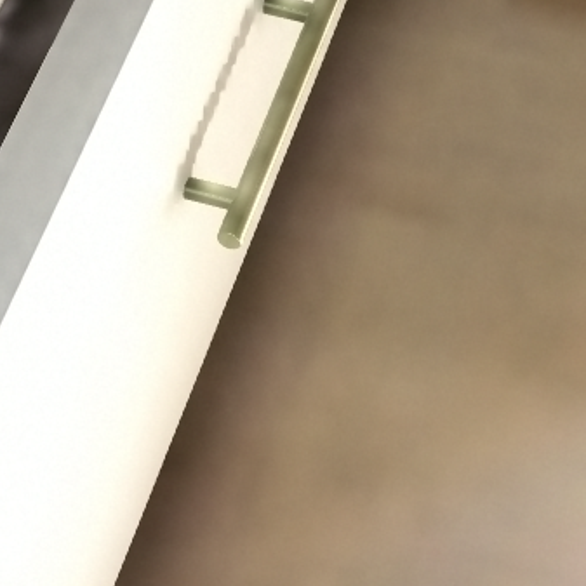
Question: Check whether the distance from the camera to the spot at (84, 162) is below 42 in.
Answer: yes

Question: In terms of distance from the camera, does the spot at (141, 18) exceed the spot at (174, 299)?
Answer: no

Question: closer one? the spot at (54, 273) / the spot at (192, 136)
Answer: the spot at (54, 273)

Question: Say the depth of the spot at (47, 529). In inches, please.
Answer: 28.5 in

